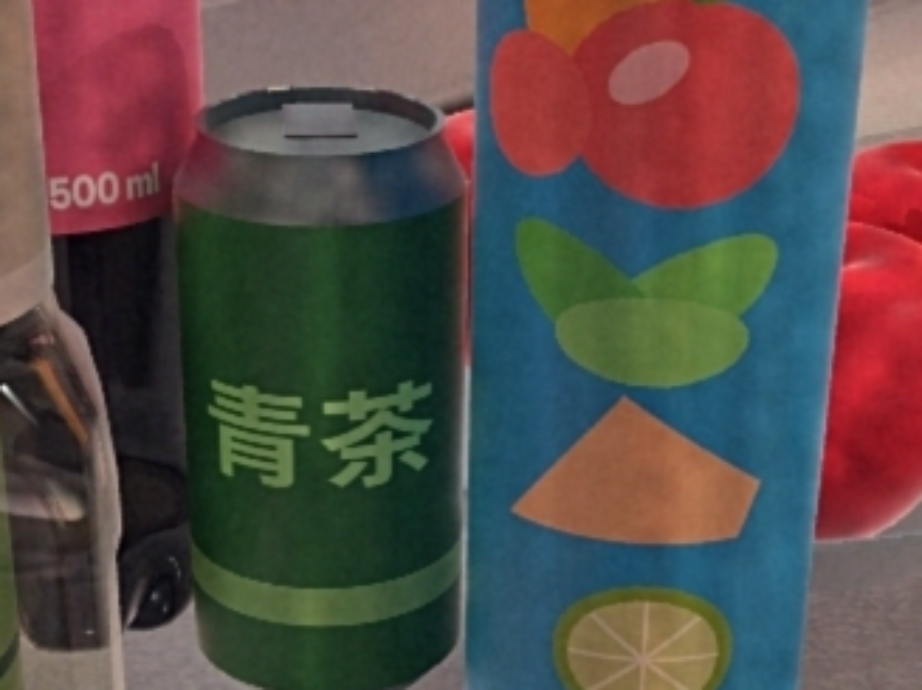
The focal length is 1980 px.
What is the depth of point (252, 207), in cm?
36.3
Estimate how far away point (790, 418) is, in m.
0.351
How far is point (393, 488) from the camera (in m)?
0.388
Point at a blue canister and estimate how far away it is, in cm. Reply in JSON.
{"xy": [655, 302], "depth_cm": 33.1}
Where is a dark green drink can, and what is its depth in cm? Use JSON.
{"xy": [370, 364], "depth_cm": 37.4}
